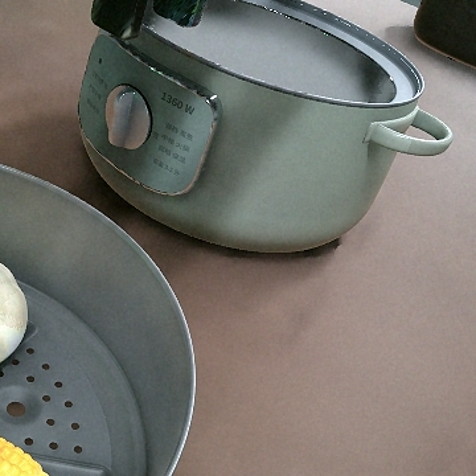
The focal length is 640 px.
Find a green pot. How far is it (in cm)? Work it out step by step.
Position in the image: (288, 175)
Endpoints: (79, 126), (446, 126)
Span in pixels = 446 - 79 = 367 px
Actual span: about 25.8 cm
Depth = focal length * actual span / span in pixels = 640 * 25.8 / 367 = 45.0 cm
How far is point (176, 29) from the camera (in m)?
0.566
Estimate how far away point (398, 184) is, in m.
0.649
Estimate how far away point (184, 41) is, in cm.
57.8
